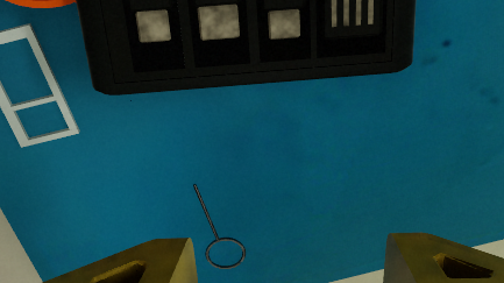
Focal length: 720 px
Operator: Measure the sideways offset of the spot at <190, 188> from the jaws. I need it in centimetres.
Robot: 2 centimetres left
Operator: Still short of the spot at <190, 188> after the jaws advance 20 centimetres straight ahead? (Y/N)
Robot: N
